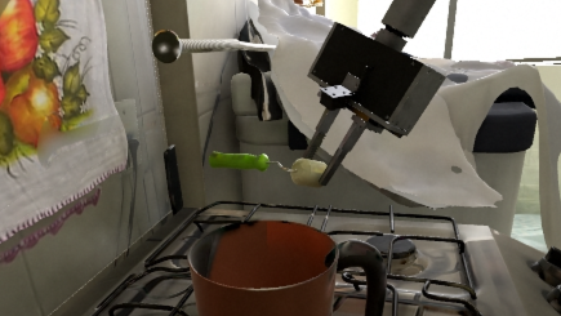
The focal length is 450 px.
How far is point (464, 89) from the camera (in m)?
0.85
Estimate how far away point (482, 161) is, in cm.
87.9
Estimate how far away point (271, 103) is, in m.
0.91
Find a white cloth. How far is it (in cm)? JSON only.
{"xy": [439, 133], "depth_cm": 80.2}
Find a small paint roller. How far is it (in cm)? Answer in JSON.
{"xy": [310, 176], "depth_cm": 59.7}
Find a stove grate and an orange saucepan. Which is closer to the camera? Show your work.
Stove grate: at (356, 212), depth ≈ 78.4 cm
Orange saucepan: at (254, 292), depth ≈ 36.9 cm
Comparison: 36.9 < 78.4
Answer: orange saucepan
